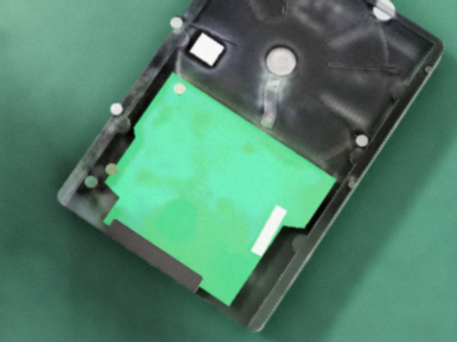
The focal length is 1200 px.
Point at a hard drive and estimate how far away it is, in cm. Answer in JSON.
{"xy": [239, 191], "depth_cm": 50.1}
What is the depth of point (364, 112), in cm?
50.9
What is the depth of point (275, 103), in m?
0.51
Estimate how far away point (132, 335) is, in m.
0.52
